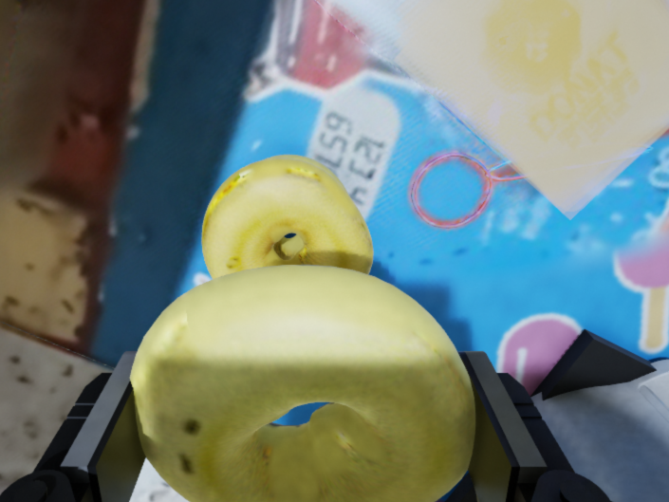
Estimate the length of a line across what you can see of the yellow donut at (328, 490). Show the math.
Actual size: about 7.5 cm
Edge pixels: (137, 430), (470, 381)
Size in the image = sqrt((470 - 137)^2 + (430 - 381)^2) = 337 px
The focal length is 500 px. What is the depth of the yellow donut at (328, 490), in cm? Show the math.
Distance = focal length * actual size / size in the image = 500 * 7.5 / 337 = 11.1 cm
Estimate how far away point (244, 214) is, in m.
0.214
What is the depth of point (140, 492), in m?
0.337
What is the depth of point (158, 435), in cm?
11.2
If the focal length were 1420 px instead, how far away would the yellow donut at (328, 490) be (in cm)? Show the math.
Distance = focal length * actual size / size in the image = 1420 * 7.5 / 337 = 31.6 cm
